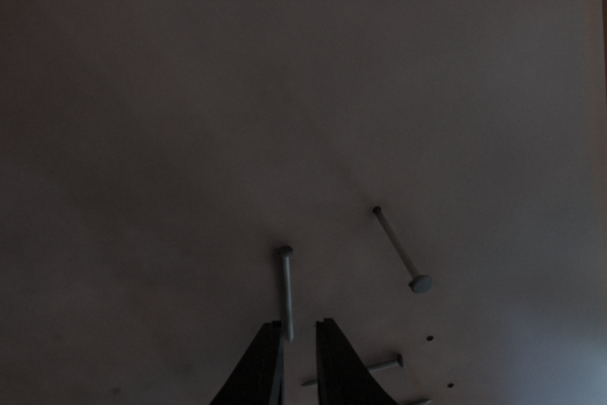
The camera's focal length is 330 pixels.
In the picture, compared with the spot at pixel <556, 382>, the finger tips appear higher.
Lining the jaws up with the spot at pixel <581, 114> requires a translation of 7.3 cm right and 6.0 cm up.
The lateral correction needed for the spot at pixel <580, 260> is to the right.
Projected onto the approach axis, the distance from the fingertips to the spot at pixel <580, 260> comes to 1.8 cm.
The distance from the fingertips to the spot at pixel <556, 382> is 11.3 cm.
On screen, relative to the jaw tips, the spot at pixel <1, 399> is lower.
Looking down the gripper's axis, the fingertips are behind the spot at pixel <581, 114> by 1.7 cm.
